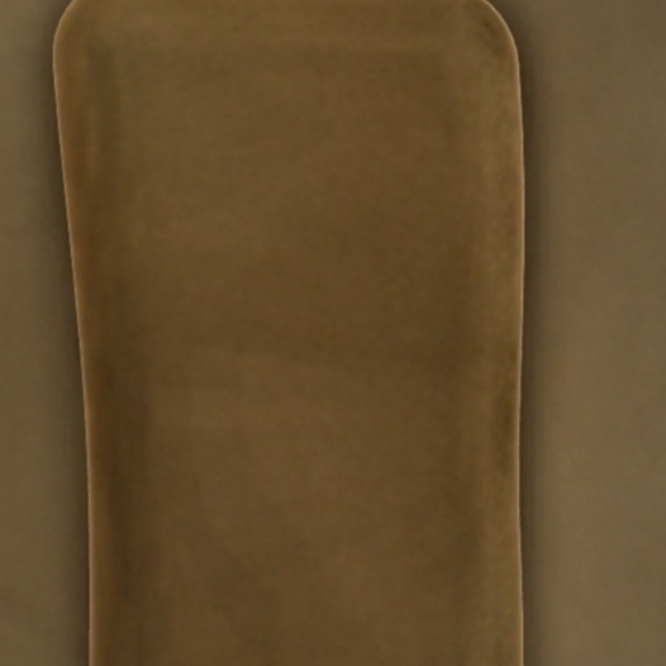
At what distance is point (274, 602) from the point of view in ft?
0.380

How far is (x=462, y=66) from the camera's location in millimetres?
109

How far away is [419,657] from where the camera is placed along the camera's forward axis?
0.383 ft

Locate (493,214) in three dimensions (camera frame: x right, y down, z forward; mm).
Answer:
(16, -12, 112)

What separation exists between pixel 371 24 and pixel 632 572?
7.4cm

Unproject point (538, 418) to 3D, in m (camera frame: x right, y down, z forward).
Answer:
(0.025, 0.010, 0.138)

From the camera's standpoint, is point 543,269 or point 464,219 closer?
point 464,219

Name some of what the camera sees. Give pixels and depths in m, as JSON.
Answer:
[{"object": "large soap bar", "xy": [374, 619], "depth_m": 0.116}]

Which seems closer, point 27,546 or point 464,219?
point 464,219

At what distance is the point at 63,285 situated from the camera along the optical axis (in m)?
0.139

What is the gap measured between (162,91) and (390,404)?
0.038m

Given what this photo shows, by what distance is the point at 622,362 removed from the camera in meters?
0.135

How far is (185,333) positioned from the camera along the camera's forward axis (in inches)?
4.40

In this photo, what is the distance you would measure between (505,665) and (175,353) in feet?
0.156

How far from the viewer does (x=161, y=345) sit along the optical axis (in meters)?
0.112

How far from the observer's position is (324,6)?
0.357ft
